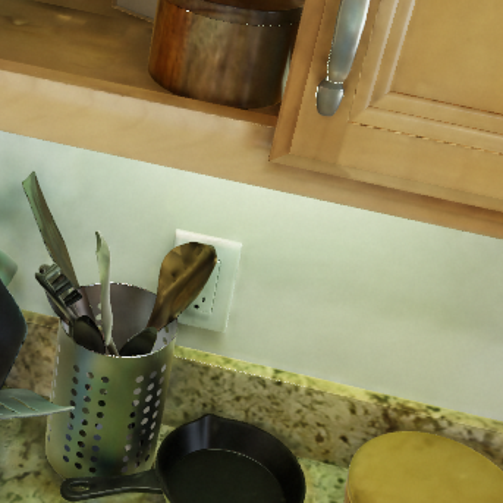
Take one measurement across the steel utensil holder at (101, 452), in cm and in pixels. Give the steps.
Actual size ≈ 11.4 cm
Edges: (51, 390), (164, 403)
Apparent size = √((164 − 51)² + (403 − 390)²) = 114 px
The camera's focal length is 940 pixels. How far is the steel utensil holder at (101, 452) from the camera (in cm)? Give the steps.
Depth = focal length × actual size / apparent size = 940 × 11.4 / 114 = 94.0 cm
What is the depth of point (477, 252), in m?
0.912
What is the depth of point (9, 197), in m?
0.986
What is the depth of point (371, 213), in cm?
91.4
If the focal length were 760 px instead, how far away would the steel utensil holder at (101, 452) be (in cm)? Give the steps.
Depth = focal length × actual size / apparent size = 760 × 11.4 / 114 = 76.0 cm
